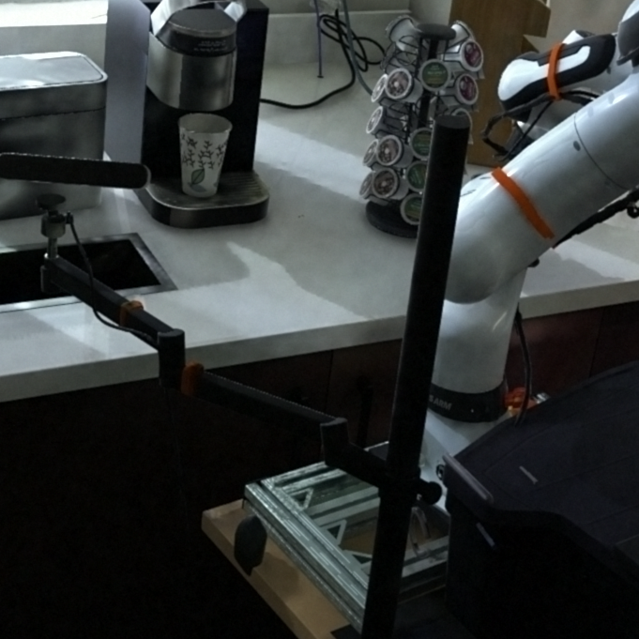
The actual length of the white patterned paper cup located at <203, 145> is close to 0.13 metres.
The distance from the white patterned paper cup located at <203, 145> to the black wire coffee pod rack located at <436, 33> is 0.41 metres.
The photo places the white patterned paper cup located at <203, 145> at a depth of 2.25 metres.
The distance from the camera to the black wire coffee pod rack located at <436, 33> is 2.26 metres.
